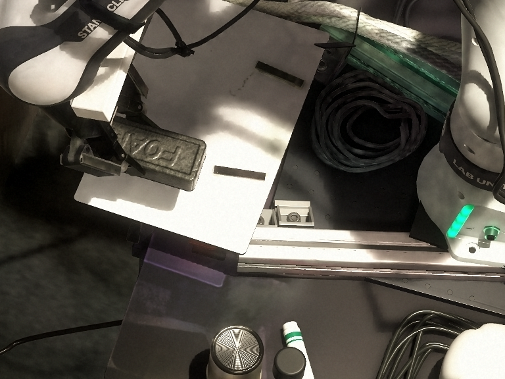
- Does the grey cable coil at (394,97) have a width larger than 18 cm?
(A) Yes (B) No
- B
- How far is the grey cable coil at (394,97) to the black cable coil at (415,358)?
(A) 128 cm (B) 32 cm (C) 64 cm
- B
